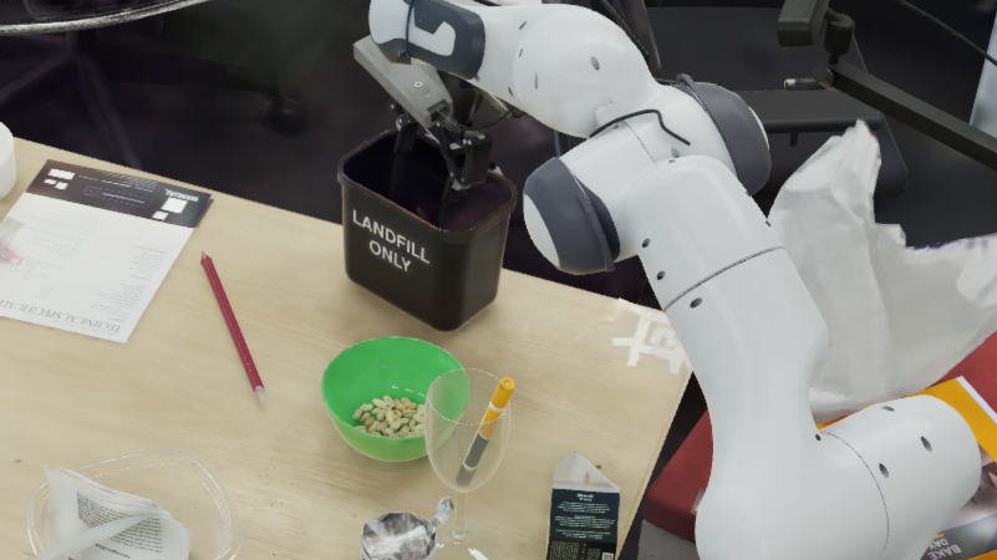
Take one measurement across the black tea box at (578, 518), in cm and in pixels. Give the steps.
True size ≈ 7.1 cm
Opposite edges: (547, 516), (618, 521)
Size in the image = √((618 − 547)² + (521 − 516)²) = 71 px
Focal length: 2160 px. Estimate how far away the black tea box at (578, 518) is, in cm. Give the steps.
Depth = focal length × true size ÷ size in the image = 2160 × 7.1 ÷ 71 = 216.0 cm
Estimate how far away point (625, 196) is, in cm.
176.8
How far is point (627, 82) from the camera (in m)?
1.837
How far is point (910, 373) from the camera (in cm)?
262.7
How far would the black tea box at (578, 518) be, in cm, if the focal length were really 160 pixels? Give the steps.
Depth = focal length × true size ÷ size in the image = 160 × 7.1 ÷ 71 = 16.0 cm
